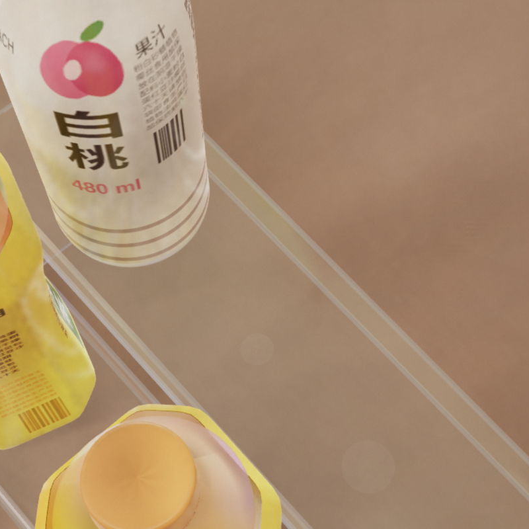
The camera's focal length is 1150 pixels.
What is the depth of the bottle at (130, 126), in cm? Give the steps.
Physical size ≈ 5.8 cm
Edges: (25, 137), (202, 120)
Size in pixels = √((202 − 25)² + (137 − 120)²) = 178 px
Distance = focal length × physical size / size in pixels = 1150 × 5.8 / 178 = 37.5 cm
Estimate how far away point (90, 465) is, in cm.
28.0
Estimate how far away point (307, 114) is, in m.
0.665
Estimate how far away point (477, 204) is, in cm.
64.7
